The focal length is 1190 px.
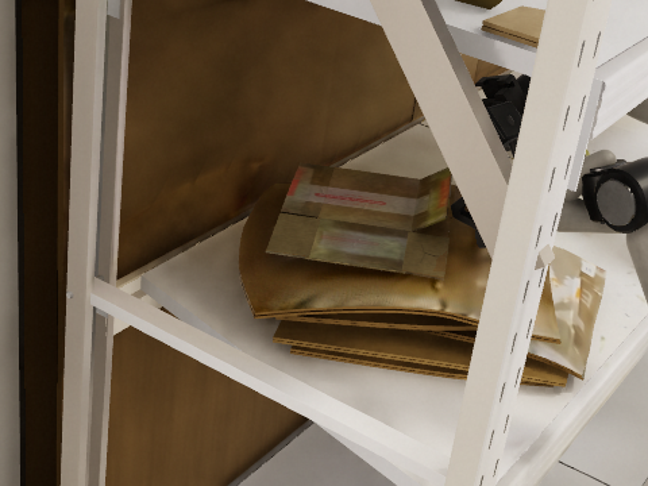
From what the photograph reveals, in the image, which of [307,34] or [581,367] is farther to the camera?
[307,34]

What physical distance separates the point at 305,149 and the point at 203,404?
38.0cm

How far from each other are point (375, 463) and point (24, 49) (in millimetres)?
566

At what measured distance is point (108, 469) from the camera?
1.51m

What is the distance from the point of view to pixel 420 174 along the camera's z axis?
1691 mm

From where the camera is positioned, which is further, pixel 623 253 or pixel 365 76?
pixel 365 76

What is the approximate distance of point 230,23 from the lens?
1368 millimetres

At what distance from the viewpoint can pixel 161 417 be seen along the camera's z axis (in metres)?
1.57

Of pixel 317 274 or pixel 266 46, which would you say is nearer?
pixel 317 274

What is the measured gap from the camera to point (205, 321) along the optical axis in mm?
1303

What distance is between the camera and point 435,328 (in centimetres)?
126.2

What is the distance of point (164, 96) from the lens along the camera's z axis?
4.335ft

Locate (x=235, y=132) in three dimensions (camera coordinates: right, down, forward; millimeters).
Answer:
(-109, -135, 1461)

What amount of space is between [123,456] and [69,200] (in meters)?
0.42

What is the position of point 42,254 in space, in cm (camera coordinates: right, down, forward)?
(-33.2, 1.4, 140.8)

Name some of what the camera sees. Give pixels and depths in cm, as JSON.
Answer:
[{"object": "brown cardboard box", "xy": [313, 219], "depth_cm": 132.6}]

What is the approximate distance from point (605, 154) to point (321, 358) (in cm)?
36.4

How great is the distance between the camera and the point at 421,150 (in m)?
1.76
